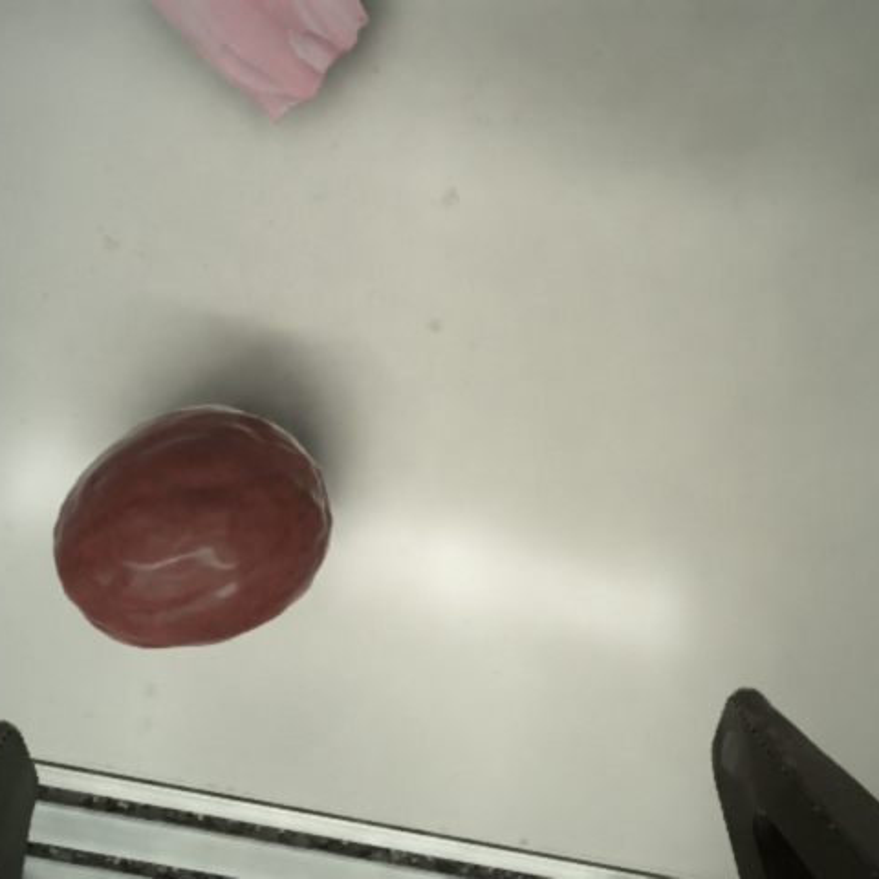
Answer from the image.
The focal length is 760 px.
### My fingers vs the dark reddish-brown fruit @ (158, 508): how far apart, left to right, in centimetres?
6.4 centimetres to the left

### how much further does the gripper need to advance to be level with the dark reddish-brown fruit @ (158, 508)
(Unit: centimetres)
Around 10.4 centimetres

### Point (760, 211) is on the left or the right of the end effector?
Right

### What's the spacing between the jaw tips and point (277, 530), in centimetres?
Around 12.5 centimetres

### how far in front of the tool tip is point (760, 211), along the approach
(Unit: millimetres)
Around 181 millimetres

